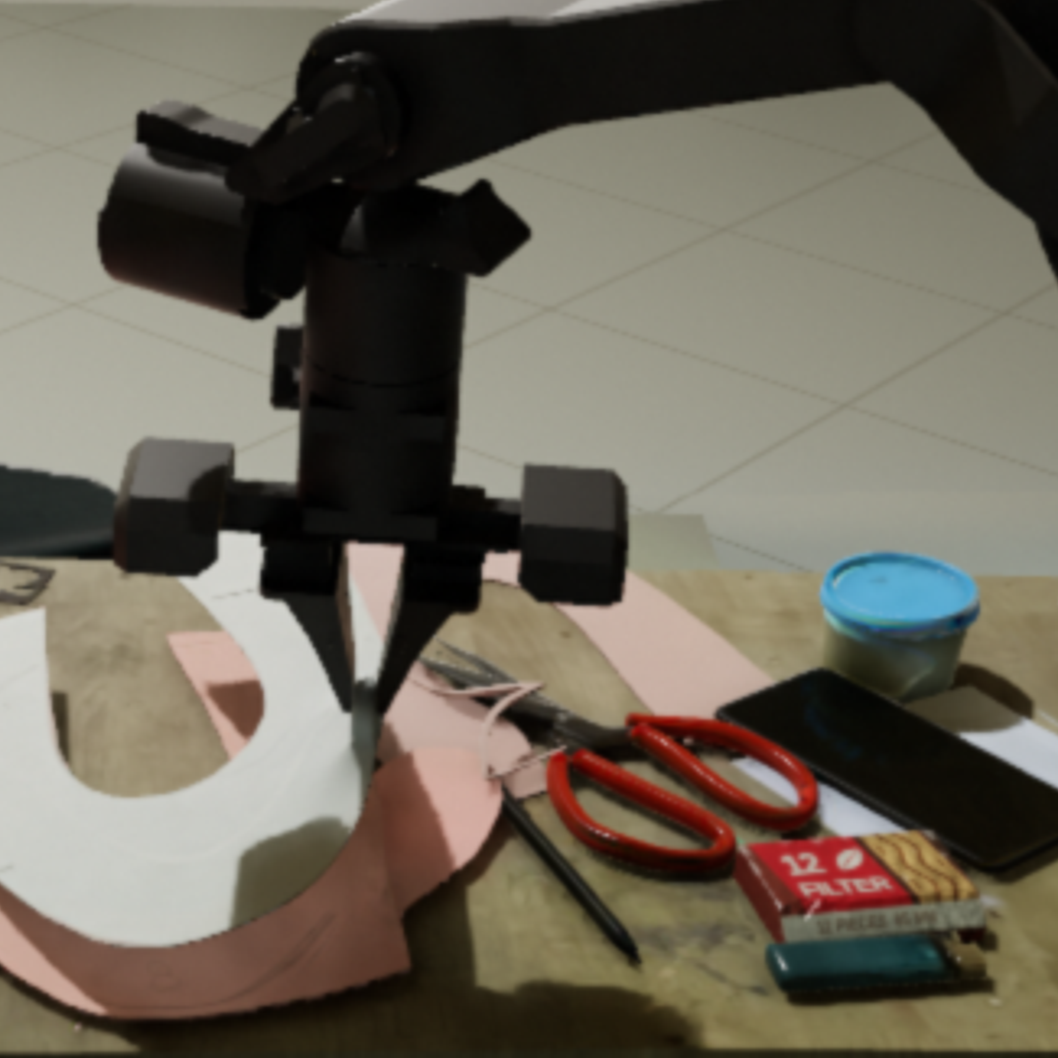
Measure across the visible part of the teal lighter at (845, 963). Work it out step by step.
Real size ≈ 8.7 cm
Edges: (768, 968), (982, 955)
Apparent size = √((982 − 768)² + (968 − 955)²) = 214 px
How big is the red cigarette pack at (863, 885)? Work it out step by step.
Real size ≈ 9.3 cm
Edges: (742, 888), (972, 884)
Apparent size = √((972 − 742)² + (888 − 884)²) = 230 px
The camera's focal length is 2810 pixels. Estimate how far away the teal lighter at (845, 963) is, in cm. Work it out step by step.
Distance = focal length × real size / apparent size = 2810 × 8.7 / 214 = 114.2 cm
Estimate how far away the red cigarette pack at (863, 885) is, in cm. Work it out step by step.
Distance = focal length × real size / apparent size = 2810 × 9.3 / 230 = 113.6 cm
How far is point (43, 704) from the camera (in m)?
1.197
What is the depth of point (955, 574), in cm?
132.5
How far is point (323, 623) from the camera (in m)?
1.038
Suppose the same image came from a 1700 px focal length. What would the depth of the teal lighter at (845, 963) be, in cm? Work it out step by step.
Distance = focal length × real size / apparent size = 1700 × 8.7 / 214 = 69.1 cm
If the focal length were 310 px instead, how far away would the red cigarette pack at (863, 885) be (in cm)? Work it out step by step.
Distance = focal length × real size / apparent size = 310 × 9.3 / 230 = 12.5 cm
